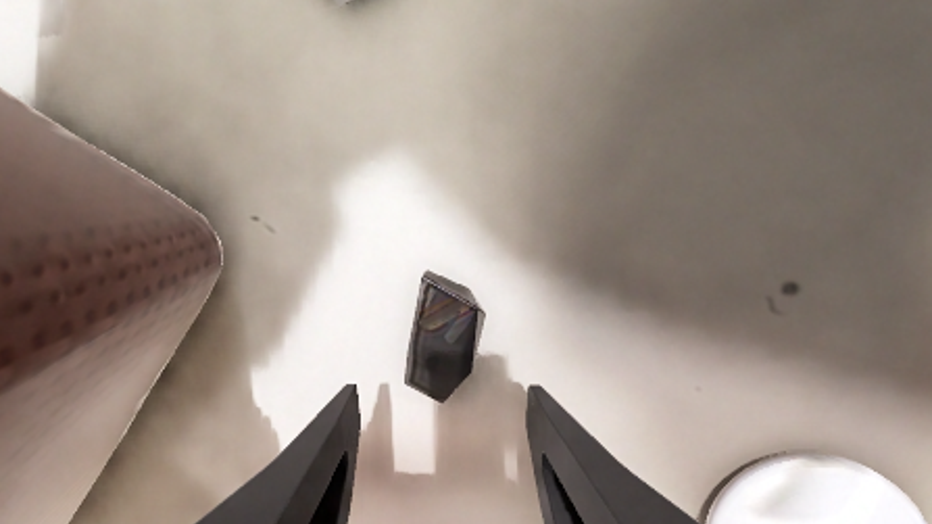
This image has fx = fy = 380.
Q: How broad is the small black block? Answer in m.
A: 0.022m
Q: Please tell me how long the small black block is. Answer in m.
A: 0.040m
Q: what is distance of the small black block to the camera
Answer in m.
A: 0.126m
